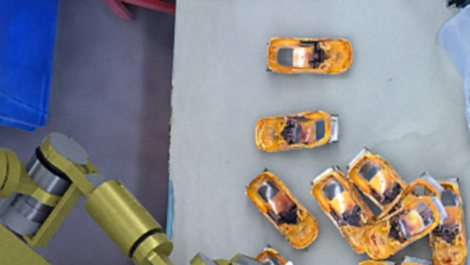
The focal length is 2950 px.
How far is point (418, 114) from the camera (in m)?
4.480
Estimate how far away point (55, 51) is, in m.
5.507
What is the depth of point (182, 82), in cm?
463.6
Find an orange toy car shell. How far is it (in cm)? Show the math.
Position in the image: (285, 50)
Edge pixels: (267, 54), (352, 56)
Span in the image = sqrt((352 - 267)^2 + (56 - 54)^2) = 85 px
Physical span: about 13.2 cm
Distance = focal length * physical span / span in the image = 2950 * 13.2 / 85 = 458.1 cm
